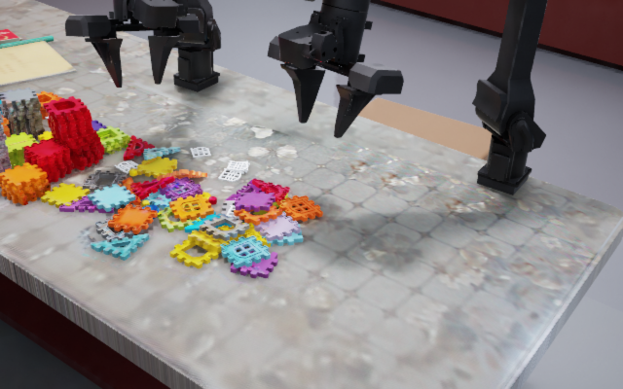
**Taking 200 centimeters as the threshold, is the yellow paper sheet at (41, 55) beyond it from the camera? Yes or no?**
no

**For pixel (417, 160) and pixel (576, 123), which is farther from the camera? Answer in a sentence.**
Between pixel (417, 160) and pixel (576, 123), the greater distance from the camera belongs to pixel (576, 123).

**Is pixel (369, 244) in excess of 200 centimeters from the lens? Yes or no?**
no

